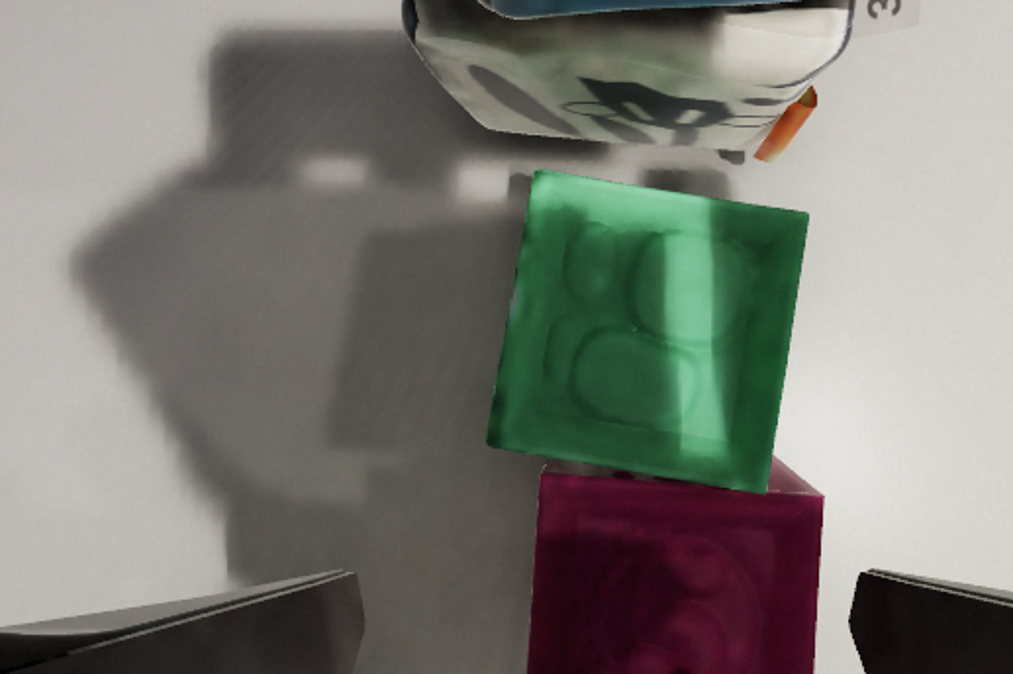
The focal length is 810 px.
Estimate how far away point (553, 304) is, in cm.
15.9
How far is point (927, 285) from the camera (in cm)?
20.5
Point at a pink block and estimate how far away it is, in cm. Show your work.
Position in the image: (712, 606)
Endpoints: (531, 606), (816, 625)
Apparent size = sqrt((816 - 531)**2 + (625 - 606)**2) = 286 px
Physical size ~ 5.3 cm
Depth = focal length * physical size / apparent size = 810 * 5.3 / 286 = 15.0 cm
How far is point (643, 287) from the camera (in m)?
0.16
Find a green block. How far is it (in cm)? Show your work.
Position in the image: (698, 361)
Endpoints: (509, 307), (789, 353)
Apparent size = sqrt((789 - 509)**2 + (353 - 307)**2) = 284 px
Physical size ~ 5.4 cm
Depth = focal length * physical size / apparent size = 810 * 5.4 / 284 = 15.4 cm
